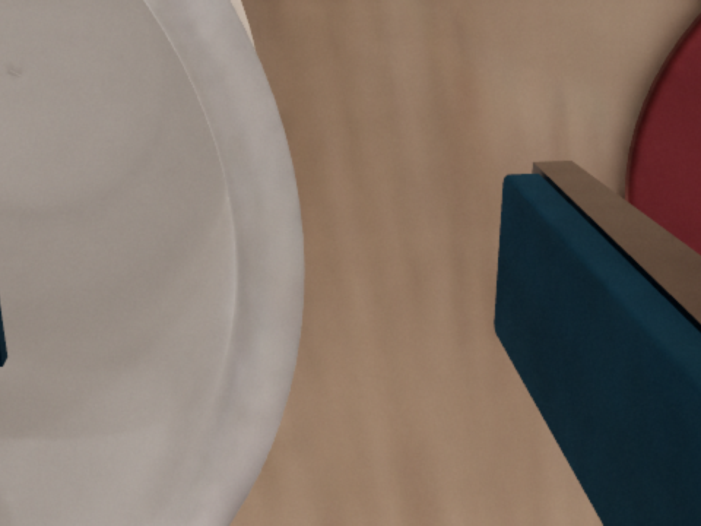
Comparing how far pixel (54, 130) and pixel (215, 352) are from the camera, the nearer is pixel (215, 352).
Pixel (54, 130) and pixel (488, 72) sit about 8.1cm from each other.
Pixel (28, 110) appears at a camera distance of 17.1cm.
